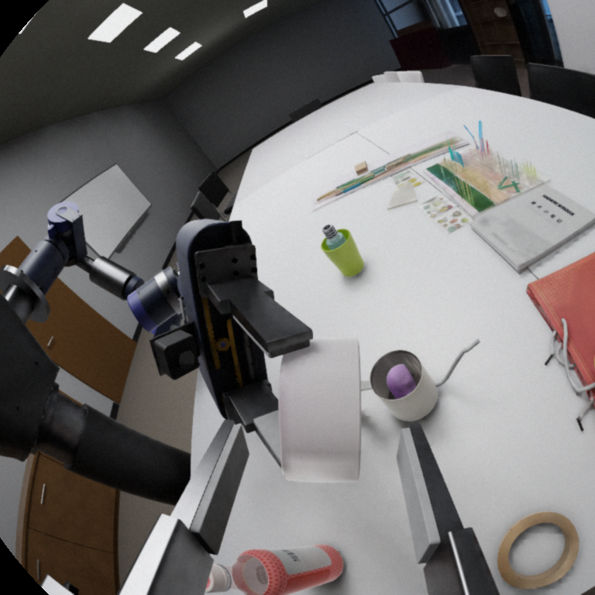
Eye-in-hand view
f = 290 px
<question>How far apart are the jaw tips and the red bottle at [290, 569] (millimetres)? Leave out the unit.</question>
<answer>255</answer>
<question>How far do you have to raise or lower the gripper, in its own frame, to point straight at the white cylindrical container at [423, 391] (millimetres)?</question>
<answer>133 down</answer>
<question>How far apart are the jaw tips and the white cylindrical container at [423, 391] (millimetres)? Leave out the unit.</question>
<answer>276</answer>
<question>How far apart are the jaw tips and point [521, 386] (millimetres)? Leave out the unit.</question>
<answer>358</answer>
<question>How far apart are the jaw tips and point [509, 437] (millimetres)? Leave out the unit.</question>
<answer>331</answer>
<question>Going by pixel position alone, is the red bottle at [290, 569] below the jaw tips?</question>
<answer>yes</answer>
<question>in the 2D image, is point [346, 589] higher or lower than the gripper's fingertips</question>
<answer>lower</answer>
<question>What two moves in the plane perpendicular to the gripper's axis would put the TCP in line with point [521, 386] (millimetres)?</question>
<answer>261 right, then 135 down</answer>
